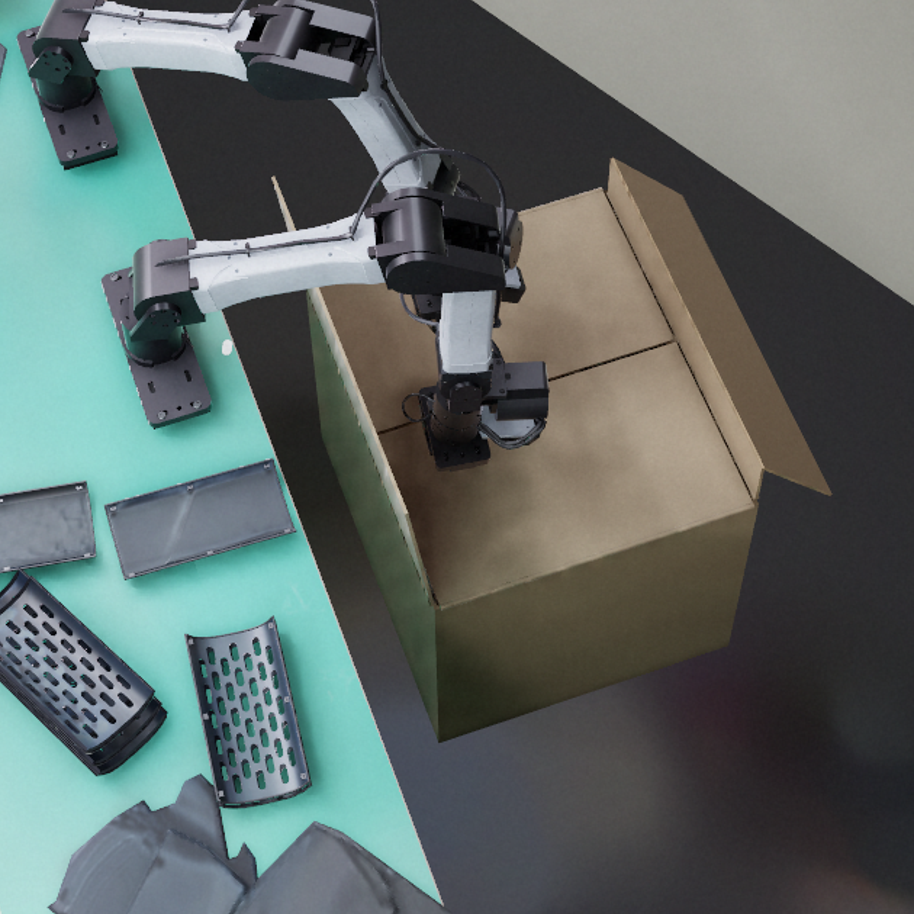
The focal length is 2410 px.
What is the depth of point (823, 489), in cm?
291.8
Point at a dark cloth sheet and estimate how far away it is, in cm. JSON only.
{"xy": [116, 875], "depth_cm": 229.0}
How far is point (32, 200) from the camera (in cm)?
270.0
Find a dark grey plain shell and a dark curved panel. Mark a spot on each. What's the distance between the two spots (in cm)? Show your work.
Dark grey plain shell: at (145, 549), depth ≈ 246.9 cm
Dark curved panel: at (7, 518), depth ≈ 248.4 cm
Gap across the image ≈ 14.7 cm
Depth gap = 248.4 - 246.9 = 1.5 cm
Straight-line distance = √(gap across the image² + depth gap²) = √(14.7² + 1.5²) = 14.8 cm
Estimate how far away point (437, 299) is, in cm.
281.3
